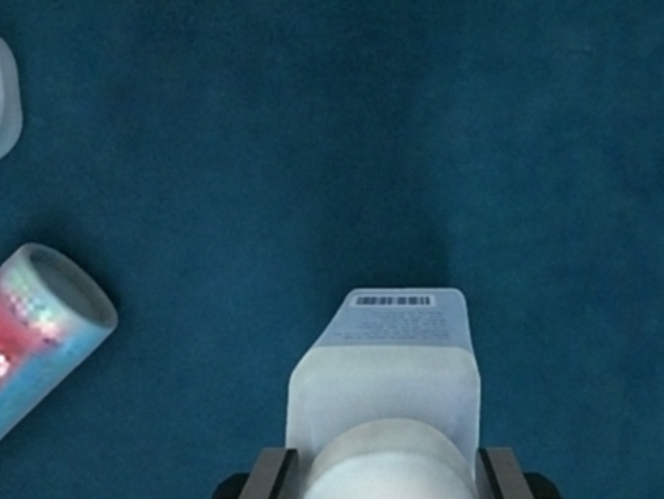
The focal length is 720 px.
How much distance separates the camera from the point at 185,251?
296mm

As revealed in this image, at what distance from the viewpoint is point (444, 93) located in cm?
28.0

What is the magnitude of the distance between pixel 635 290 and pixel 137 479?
21.4cm

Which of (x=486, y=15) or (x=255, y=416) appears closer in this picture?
(x=486, y=15)

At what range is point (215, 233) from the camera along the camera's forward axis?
29.4 cm

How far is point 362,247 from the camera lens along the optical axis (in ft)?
0.95

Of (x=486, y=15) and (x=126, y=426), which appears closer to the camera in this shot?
(x=486, y=15)

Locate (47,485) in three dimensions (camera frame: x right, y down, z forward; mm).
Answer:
(-114, 95, 310)

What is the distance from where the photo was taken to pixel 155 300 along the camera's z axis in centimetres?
29.9

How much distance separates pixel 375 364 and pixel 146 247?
0.16 m

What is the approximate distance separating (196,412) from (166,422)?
0.01m

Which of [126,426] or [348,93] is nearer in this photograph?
[348,93]

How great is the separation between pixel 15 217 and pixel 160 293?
6.6 cm

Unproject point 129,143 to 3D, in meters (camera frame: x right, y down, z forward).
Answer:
(-0.080, -0.042, 0.294)

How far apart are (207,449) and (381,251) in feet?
0.35

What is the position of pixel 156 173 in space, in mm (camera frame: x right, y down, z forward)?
(-69, -30, 294)

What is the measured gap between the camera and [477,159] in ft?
0.92

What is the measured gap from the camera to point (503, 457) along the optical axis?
0.459 ft

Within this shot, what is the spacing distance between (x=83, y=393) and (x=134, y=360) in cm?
2.5

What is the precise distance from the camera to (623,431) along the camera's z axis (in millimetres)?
286

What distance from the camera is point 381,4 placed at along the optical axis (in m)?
0.28
